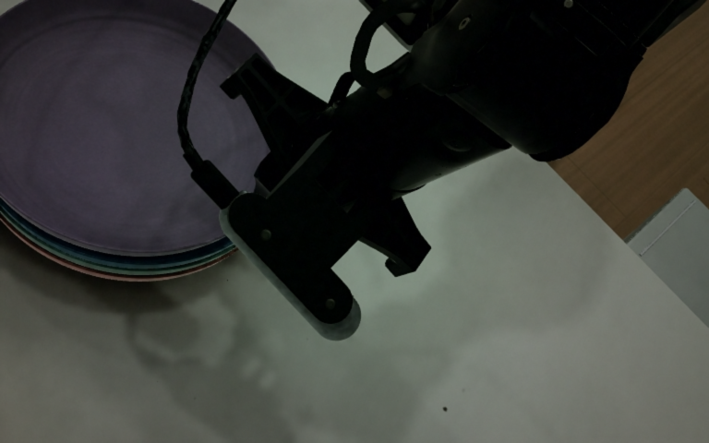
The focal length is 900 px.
### Now determine: the surface at (28, 183) or the surface at (554, 167), which is farther from the camera?
surface at (554, 167)

### Now determine: the surface at (546, 200) or the surface at (317, 367), which is farther from the camera?
surface at (546, 200)

### Now determine: the surface at (575, 88) or the surface at (65, 95), which is farther from the camera?
surface at (65, 95)

### dist the surface at (317, 367) to the surface at (545, 187)? Use centimeters. Number only.
25.8

### Report the depth value at the surface at (545, 187). Use centimeters. Number only.
71.8

